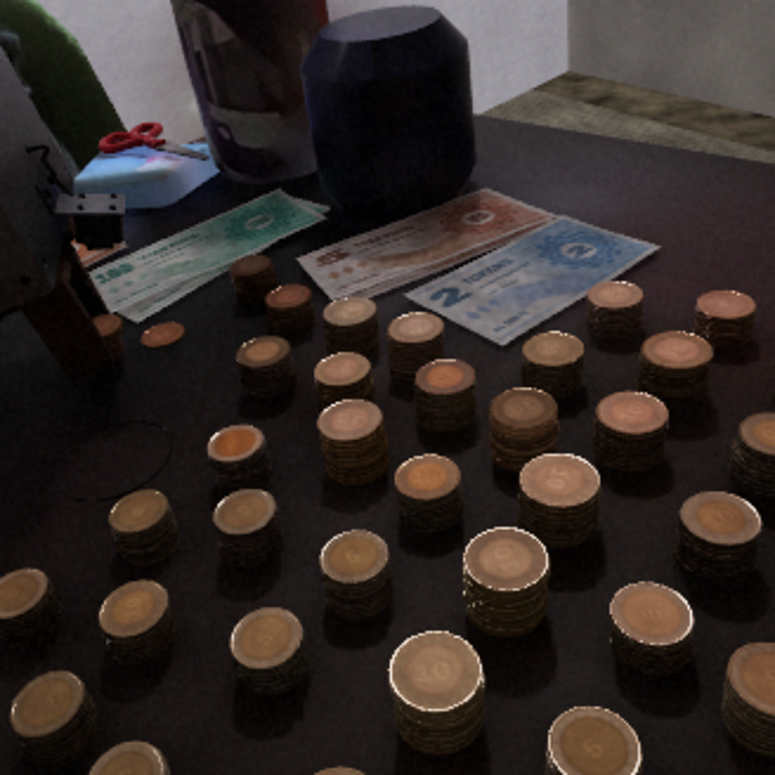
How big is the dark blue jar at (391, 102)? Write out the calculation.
Actual span ≈ 14.1 cm
Opposite edges: (376, 9), (410, 217)
Apparent span = √((410 - 376)² + (217 - 9)²) = 211 px
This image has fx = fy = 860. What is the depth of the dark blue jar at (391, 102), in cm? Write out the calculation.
Depth = focal length · actual span / apparent span = 860 · 14.1 / 211 = 57.5 cm
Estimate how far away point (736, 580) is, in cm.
30.0
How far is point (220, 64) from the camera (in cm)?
62.6
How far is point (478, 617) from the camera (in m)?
0.30
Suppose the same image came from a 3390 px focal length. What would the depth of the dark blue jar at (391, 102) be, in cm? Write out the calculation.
Depth = focal length · actual span / apparent span = 3390 · 14.1 / 211 = 226.5 cm
